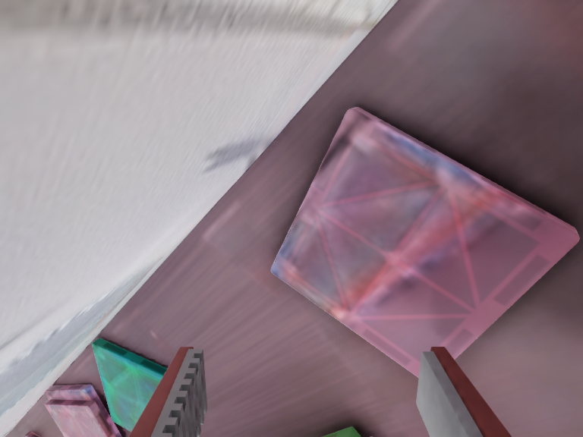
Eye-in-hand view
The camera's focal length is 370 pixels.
Compute the depth of pixel (549, 125) in camera coordinates. Answer in a sentence. In camera coordinates, pixel (549, 125) has a depth of 0.101 metres.
Compute the depth of pixel (128, 410) in camera coordinates. Answer in a sentence. In camera coordinates, pixel (128, 410) has a depth of 0.261 metres.
Compute the depth of pixel (192, 278) in camera coordinates. Answer in a sentence. In camera coordinates, pixel (192, 278) has a depth of 0.190 metres.
Compute the depth of the pink square tile located at (389, 240) in camera coordinates. Answer in a sentence. In camera coordinates, the pink square tile located at (389, 240) has a depth of 0.126 metres.
Compute the depth of pixel (469, 168) in camera coordinates. Answer in a sentence. In camera coordinates, pixel (469, 168) has a depth of 0.112 metres.
Compute the depth of pixel (275, 246) in camera coordinates. Answer in a sentence. In camera coordinates, pixel (275, 246) has a depth of 0.158 metres.
